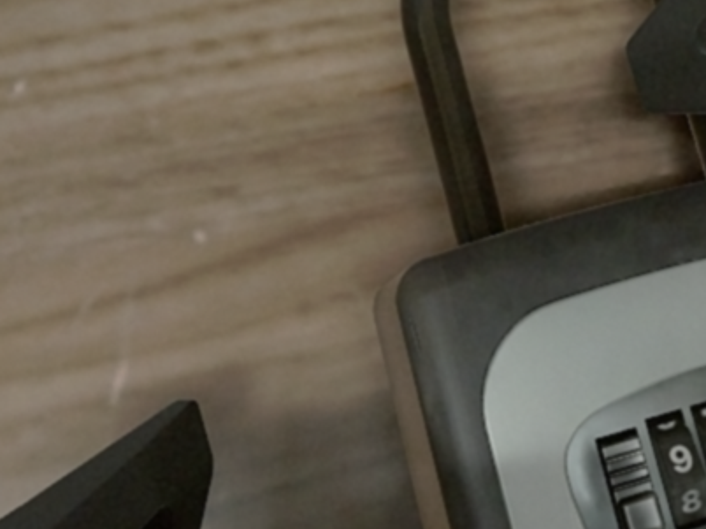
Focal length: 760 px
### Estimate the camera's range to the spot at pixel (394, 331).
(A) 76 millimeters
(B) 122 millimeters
B

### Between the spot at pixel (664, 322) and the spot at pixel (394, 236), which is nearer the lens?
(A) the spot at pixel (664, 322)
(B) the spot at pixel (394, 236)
A

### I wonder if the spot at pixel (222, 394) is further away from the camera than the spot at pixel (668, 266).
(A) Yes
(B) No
A

